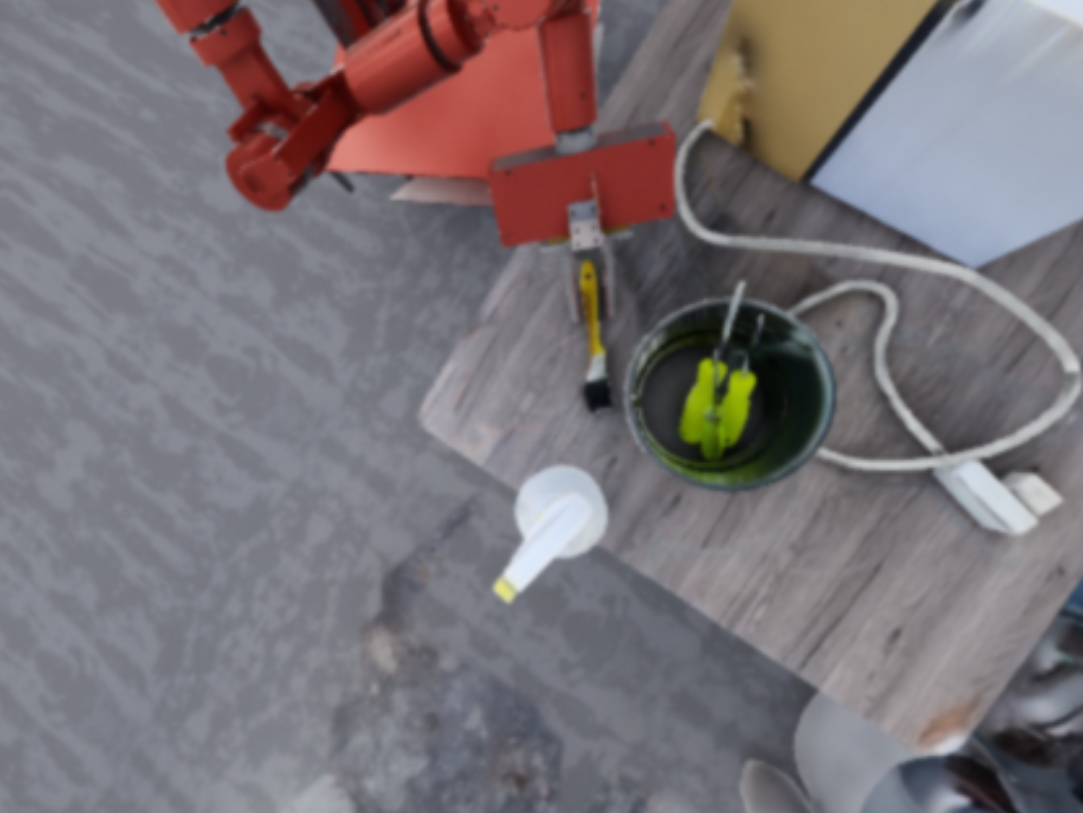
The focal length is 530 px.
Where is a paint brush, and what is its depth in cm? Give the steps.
Location: (598, 377)
Edges: (581, 281), (600, 409)
Apparent span = √((600 - 581)² + (409 - 281)²) = 129 px
Physical span ≈ 14.8 cm
Distance from the camera = focal length · physical span / apparent span = 530 · 14.8 / 129 = 60.8 cm
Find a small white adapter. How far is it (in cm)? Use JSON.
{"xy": [1037, 497], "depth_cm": 47.8}
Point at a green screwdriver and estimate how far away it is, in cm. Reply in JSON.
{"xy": [697, 409], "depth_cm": 52.0}
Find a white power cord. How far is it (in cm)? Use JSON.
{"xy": [1071, 388], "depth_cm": 47.2}
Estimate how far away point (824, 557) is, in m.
0.542
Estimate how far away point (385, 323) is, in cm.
142.5
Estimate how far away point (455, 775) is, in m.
1.281
